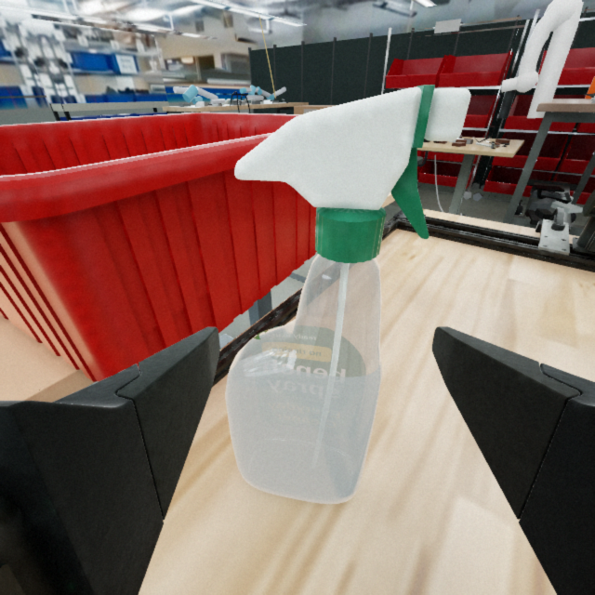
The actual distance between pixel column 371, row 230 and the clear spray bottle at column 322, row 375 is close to 8.2 cm.
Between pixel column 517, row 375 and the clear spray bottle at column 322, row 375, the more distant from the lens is the clear spray bottle at column 322, row 375.
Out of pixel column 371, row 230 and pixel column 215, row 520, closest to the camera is pixel column 371, row 230.
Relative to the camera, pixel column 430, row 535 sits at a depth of 22.5 cm.
